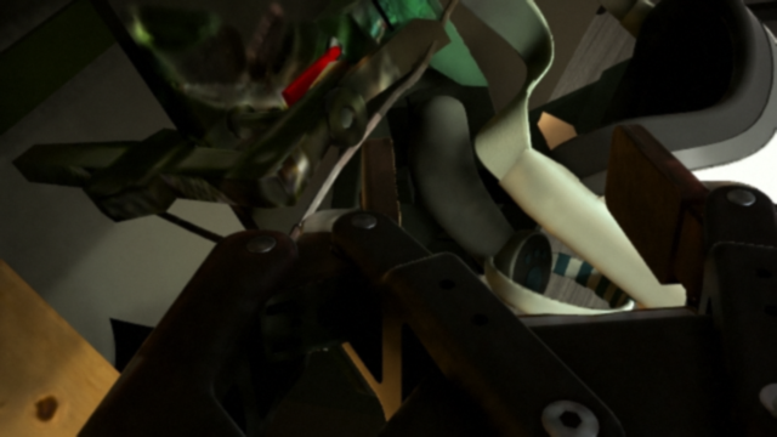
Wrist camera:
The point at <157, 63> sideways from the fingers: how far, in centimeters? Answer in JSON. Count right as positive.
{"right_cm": -12.4}
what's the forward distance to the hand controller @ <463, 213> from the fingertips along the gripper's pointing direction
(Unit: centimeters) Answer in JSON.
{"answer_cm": 20.4}
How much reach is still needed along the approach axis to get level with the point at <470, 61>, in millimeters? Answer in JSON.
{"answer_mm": 283}
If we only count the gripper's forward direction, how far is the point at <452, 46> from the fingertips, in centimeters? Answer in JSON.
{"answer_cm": 26.9}
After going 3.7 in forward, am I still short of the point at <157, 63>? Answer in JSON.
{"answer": true}
